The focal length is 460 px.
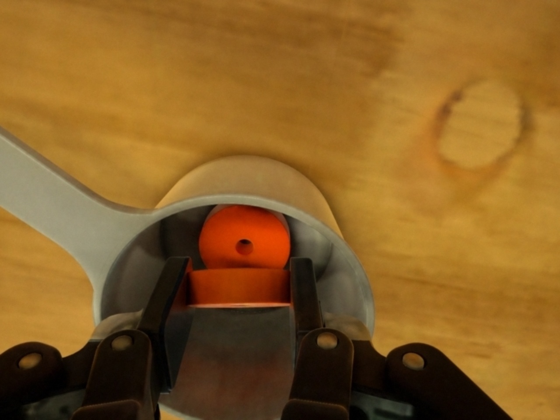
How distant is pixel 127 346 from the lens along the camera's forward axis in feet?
0.338

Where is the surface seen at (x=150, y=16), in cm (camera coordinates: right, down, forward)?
(-4.6, -6.9, 16.2)

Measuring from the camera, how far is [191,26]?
16.3cm

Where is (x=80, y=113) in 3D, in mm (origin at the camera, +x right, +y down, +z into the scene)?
(-76, -37, 175)

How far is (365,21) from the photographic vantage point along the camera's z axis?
163mm

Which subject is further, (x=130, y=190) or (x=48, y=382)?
(x=130, y=190)

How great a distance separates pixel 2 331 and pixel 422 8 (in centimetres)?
22.7

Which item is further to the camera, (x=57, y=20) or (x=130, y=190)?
(x=130, y=190)

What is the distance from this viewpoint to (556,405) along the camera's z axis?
9.19 inches

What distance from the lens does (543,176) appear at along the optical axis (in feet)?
0.610

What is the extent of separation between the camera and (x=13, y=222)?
193 millimetres

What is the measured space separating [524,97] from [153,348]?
0.158 m

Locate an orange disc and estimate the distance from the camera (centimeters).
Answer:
(260, 289), 13.1 centimeters

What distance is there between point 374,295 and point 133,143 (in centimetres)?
12.3

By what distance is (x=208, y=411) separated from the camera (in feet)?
0.523

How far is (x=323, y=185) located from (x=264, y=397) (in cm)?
8.4

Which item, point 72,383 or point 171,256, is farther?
point 171,256

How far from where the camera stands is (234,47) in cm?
16.6
